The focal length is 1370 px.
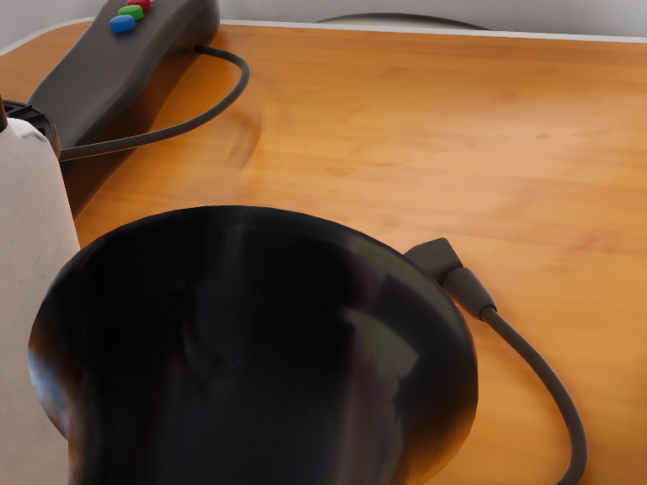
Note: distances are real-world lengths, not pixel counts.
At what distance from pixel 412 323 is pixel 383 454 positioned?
37 millimetres

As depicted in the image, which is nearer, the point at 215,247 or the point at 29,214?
the point at 215,247

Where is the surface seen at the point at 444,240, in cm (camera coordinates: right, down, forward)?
(5.1, -0.1, 57.8)

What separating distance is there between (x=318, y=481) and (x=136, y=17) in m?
0.55

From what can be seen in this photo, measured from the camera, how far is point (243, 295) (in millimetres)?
359

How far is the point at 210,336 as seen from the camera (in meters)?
0.35

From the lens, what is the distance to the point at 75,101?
0.72 metres

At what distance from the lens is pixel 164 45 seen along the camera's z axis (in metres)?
0.80

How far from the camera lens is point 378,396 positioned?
36.5 centimetres

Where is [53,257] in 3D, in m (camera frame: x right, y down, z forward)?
(-0.085, 0.005, 0.431)

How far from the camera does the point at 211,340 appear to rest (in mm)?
354

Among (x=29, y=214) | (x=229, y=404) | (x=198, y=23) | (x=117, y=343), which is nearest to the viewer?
(x=229, y=404)

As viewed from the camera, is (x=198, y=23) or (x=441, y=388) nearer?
(x=441, y=388)

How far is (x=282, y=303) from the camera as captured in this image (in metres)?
0.36

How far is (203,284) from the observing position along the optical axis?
0.36 m

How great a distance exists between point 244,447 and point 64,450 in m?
0.14

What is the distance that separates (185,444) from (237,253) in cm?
5.5

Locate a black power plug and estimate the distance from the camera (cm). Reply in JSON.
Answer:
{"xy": [478, 304], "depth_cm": 53.4}
